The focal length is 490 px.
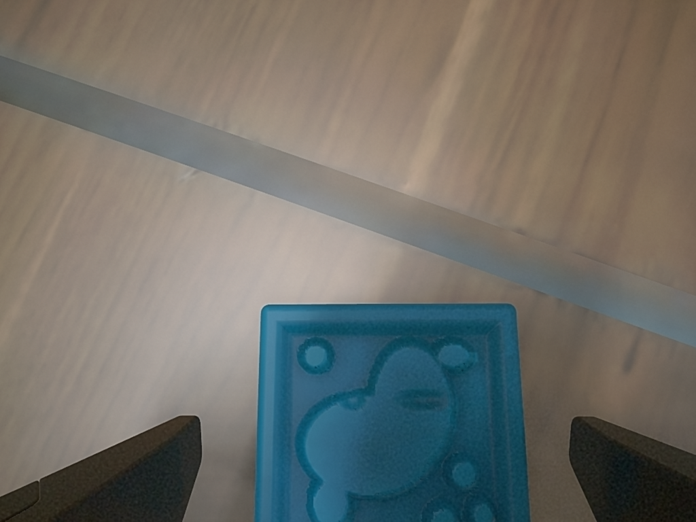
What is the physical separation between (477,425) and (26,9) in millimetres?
210

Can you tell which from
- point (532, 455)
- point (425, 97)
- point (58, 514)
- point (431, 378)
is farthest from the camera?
point (425, 97)

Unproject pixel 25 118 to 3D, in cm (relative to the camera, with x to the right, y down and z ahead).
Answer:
(-11.4, -5.0, 17.4)

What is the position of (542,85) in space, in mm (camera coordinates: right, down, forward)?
(68, -61, 173)

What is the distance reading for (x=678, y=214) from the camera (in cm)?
16.3

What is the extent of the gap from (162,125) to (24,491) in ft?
0.439

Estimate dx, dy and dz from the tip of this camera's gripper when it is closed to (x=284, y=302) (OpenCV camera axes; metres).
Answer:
(-0.028, -0.025, 0.055)

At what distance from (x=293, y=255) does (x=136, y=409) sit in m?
0.069

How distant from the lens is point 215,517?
148mm

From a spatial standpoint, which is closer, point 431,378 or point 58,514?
point 58,514

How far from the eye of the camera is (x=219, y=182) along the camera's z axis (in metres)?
0.168

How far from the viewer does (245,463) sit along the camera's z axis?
15.1cm

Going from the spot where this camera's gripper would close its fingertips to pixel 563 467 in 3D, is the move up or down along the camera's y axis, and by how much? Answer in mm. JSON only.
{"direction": "down", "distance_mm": 24}

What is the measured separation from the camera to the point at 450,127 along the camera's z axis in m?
0.171

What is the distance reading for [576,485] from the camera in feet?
0.485

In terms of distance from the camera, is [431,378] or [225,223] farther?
[225,223]

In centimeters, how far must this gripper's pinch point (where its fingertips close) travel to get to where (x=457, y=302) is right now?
6.6

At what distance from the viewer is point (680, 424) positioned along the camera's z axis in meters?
0.151

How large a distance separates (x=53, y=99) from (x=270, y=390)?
5.63 inches

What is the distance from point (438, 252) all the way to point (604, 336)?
0.058 m

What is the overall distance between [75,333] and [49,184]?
53 millimetres

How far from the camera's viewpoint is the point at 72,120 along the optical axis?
17.4 cm

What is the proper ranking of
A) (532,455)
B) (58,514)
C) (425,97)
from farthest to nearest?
(425,97) > (532,455) > (58,514)

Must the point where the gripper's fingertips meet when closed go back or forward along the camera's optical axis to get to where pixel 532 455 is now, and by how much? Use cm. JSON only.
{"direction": "forward", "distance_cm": 4.5}

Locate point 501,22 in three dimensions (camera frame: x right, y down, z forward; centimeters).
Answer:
(5.5, -8.6, 17.8)

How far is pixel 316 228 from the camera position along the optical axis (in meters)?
0.165
